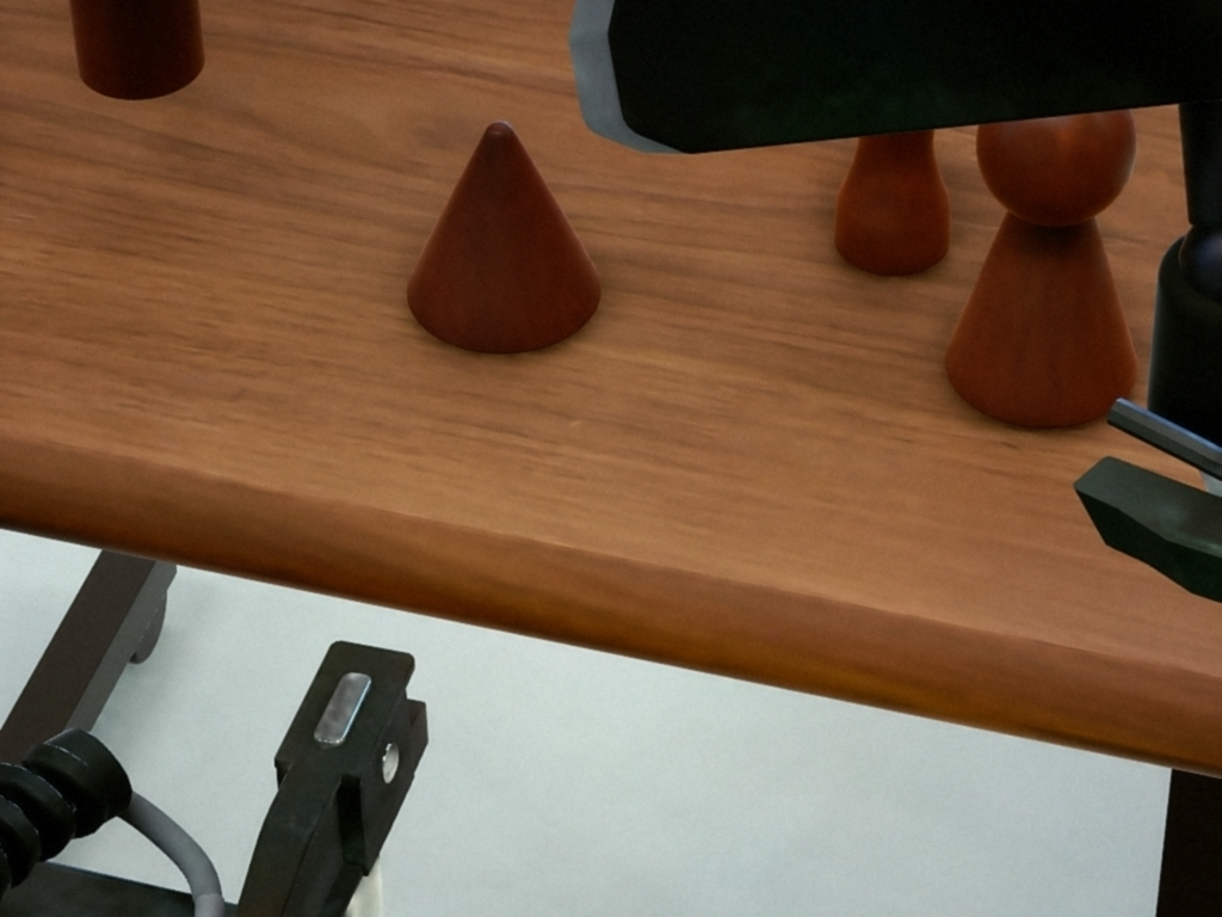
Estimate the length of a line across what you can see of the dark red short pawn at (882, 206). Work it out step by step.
Real size ≈ 2.4 cm
Edges: (835, 211), (949, 199)
Apparent size = sqrt((949 - 835)^2 + (211 - 199)^2) = 115 px
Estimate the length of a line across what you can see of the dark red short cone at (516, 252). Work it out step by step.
Real size ≈ 3.8 cm
Edges: (440, 214), (600, 296)
Apparent size = sqrt((600 - 440)^2 + (296 - 214)^2) = 180 px
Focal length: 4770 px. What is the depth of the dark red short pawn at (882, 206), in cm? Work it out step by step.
Depth = focal length * real size / apparent size = 4770 * 2.4 / 115 = 99.5 cm
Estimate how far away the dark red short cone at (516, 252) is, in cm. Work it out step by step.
Depth = focal length * real size / apparent size = 4770 * 3.8 / 180 = 100.7 cm
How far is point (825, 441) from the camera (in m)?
0.951
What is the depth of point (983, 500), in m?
0.937
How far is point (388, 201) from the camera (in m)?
1.009
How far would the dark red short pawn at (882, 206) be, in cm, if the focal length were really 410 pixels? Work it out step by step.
Depth = focal length * real size / apparent size = 410 * 2.4 / 115 = 8.6 cm
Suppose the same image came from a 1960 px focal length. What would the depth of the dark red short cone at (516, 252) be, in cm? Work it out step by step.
Depth = focal length * real size / apparent size = 1960 * 3.8 / 180 = 41.4 cm
